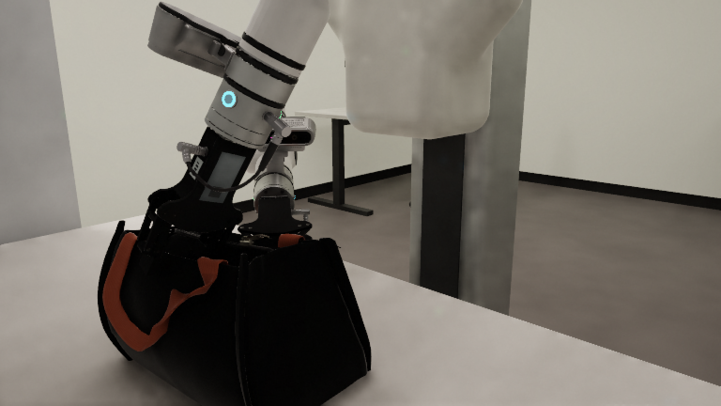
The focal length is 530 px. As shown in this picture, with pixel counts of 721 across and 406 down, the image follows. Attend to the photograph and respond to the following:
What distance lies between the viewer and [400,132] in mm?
852

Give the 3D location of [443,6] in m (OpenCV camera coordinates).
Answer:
(0.119, -0.281, 0.754)

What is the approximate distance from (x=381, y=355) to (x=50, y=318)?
0.456m

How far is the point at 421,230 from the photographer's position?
42.44 inches

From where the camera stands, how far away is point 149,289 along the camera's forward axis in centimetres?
51.0

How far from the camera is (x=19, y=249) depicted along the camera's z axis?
98.7cm

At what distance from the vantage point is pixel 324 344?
0.522 metres

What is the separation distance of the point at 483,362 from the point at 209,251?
331 millimetres

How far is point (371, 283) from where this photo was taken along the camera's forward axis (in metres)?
0.829

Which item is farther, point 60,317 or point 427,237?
point 427,237

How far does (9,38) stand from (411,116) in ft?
2.508

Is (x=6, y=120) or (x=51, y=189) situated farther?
(x=51, y=189)

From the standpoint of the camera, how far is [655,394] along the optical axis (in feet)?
1.794

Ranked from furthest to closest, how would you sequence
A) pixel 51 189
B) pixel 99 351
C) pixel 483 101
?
pixel 51 189 > pixel 483 101 > pixel 99 351

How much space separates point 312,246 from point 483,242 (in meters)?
0.566

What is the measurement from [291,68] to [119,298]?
1.003 ft

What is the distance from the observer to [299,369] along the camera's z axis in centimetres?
49.4

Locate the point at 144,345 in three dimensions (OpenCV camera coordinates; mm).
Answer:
(-211, 139, 515)

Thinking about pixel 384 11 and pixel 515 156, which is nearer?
pixel 384 11

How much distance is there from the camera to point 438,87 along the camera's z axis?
2.595ft

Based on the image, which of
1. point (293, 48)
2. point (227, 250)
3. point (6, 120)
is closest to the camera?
point (293, 48)

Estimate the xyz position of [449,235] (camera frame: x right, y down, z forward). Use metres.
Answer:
(0.173, 0.063, 1.028)

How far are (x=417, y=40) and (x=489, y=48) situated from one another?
15.1 cm
